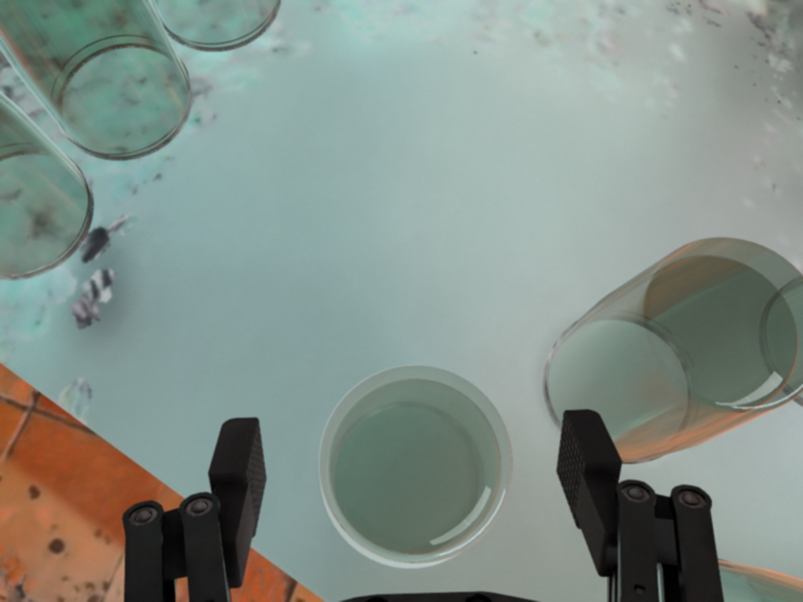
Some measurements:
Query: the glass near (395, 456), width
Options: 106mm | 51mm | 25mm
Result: 51mm
